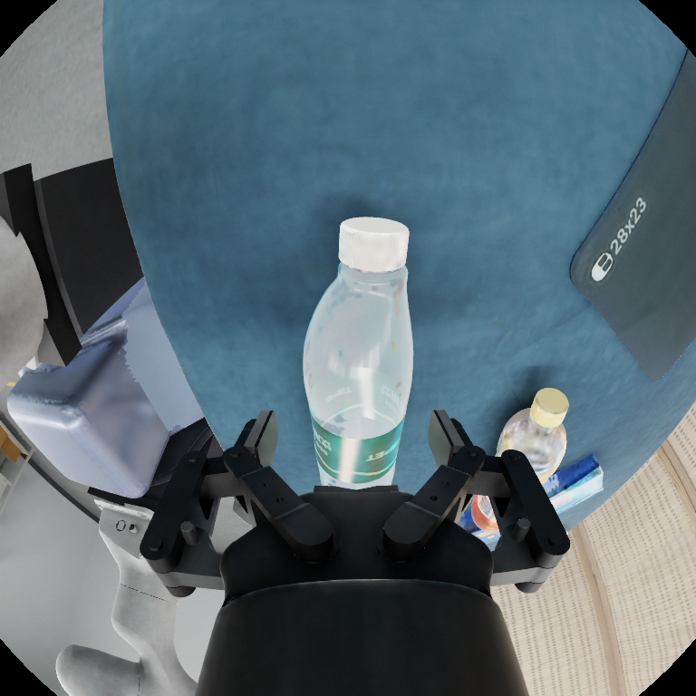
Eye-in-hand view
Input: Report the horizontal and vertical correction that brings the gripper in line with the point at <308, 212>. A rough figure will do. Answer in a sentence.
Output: Aiming the tool tip at the point at <308, 212> without moving forward requires 2 centimetres to the left and 11 centimetres up.
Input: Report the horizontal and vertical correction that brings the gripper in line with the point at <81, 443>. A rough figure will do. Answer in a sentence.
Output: Aiming the tool tip at the point at <81, 443> without moving forward requires 32 centimetres to the left and 10 centimetres down.
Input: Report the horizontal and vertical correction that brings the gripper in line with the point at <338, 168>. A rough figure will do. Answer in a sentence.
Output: Aiming the tool tip at the point at <338, 168> without moving forward requires 1 centimetre to the left and 14 centimetres up.
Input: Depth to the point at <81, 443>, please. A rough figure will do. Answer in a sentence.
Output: Along the camera's viewing axis, the point at <81, 443> is 27 centimetres out.
